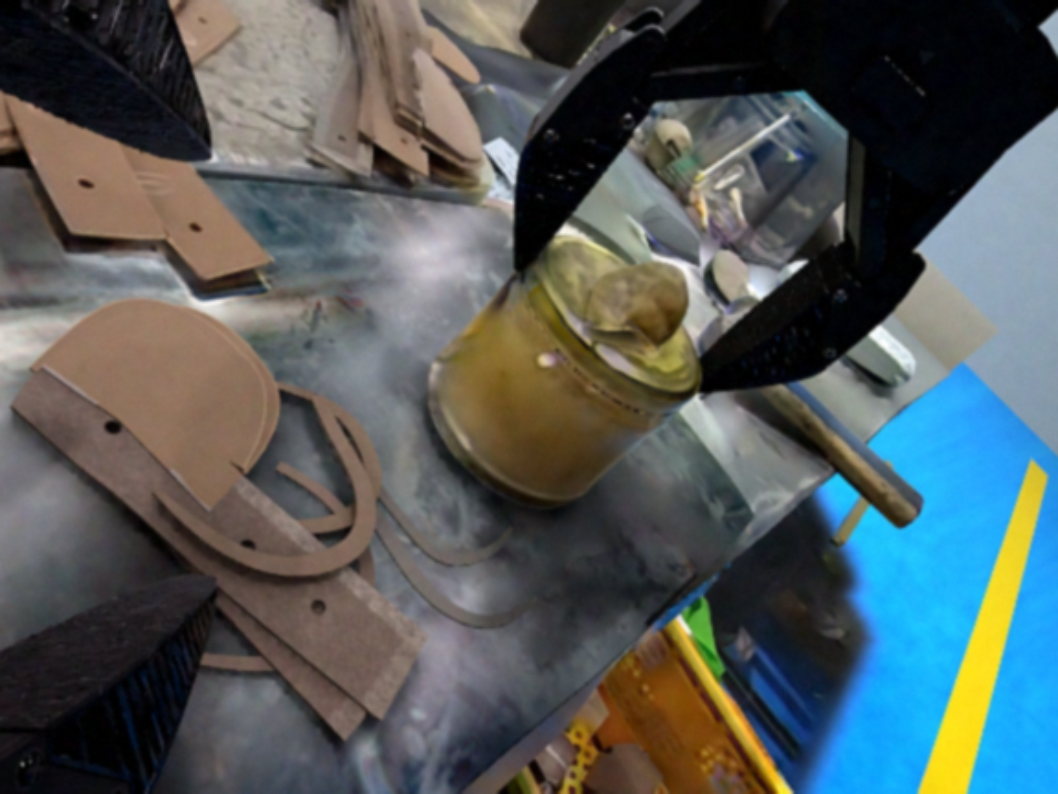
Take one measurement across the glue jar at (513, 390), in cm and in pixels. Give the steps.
True size ≈ 8.2 cm
Edge pixels: (455, 336), (604, 475)
Size in pixels = √((604 - 455)² + (475 - 336)²) = 204 px
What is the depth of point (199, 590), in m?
0.170
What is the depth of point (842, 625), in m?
1.855
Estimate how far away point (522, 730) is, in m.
0.259
